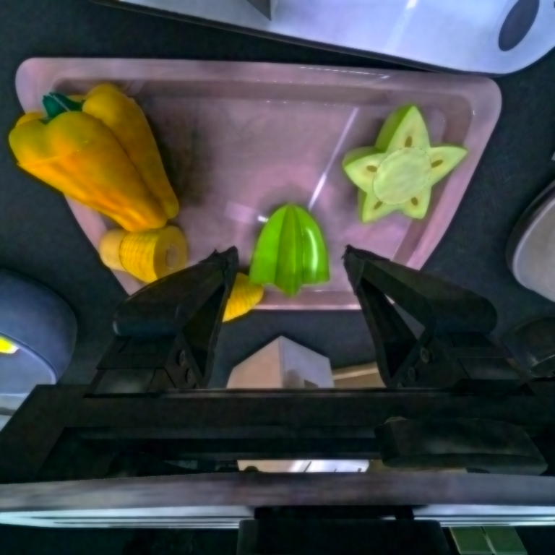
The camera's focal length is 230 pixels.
<question>Which is closer to where the photo was taken from, point [70, 399] or point [37, 1]? Return JSON.</question>
<answer>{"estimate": "point [70, 399]"}</answer>
<question>From where the camera stands, is point [367, 31] or point [35, 186] closer? Return JSON.</question>
<answer>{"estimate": "point [367, 31]"}</answer>
<question>From the camera, how far is point [376, 479]? Answer in metres. Return JSON.</question>
<answer>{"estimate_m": 0.034}</answer>
<question>How far off is point [440, 294] from whoever took this picture? Answer in metres. Return JSON.</question>
<answer>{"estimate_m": 0.077}</answer>
<question>What's the depth to point [238, 142]? Answer in metres. Return JSON.</question>
<answer>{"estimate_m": 0.121}</answer>
<question>Estimate the distance that separates point [440, 294] and point [37, 1]. Answer in metres. Return JSON.</question>
<answer>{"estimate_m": 0.186}</answer>
<question>If you measured straight from point [238, 142] to point [70, 399] with a ruler, what would you get? Answer in metres. Return JSON.</question>
<answer>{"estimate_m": 0.124}</answer>
